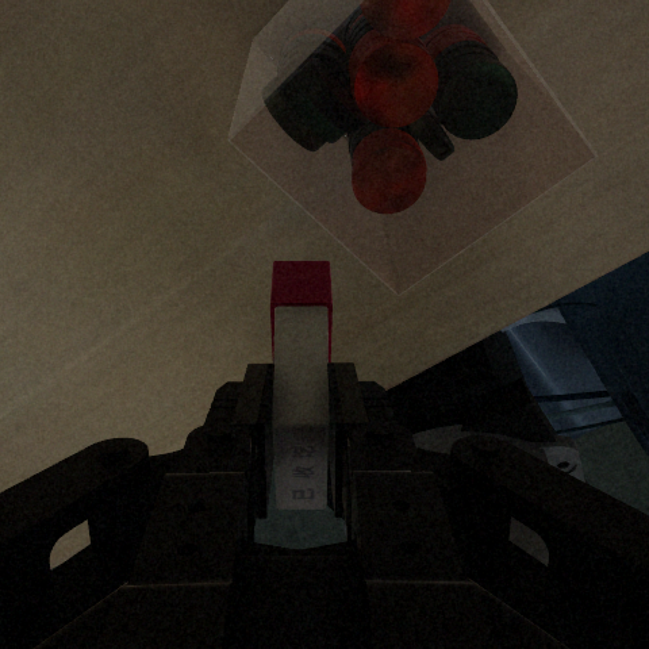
**Would you say the clear box near (381, 125) is less than 20 centimetres from the gripper's fingertips?**
yes

